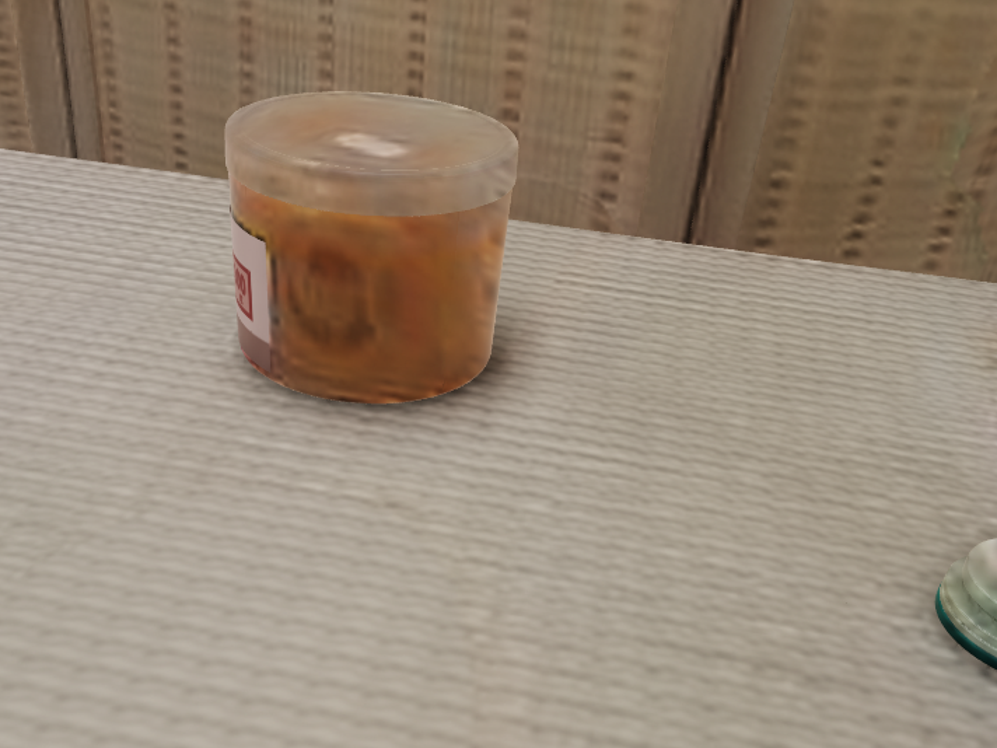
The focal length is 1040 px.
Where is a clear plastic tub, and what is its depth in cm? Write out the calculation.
Position in the image: (367, 318)
Edges: (235, 284), (498, 300)
Apparent span = sqrt((498 - 235)^2 + (300 - 284)^2) = 263 px
True span ≈ 7.7 cm
Distance = focal length * true span / apparent span = 1040 * 7.7 / 263 = 30.4 cm
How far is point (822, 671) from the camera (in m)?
0.23
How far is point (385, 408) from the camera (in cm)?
30.3
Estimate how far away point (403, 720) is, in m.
0.20
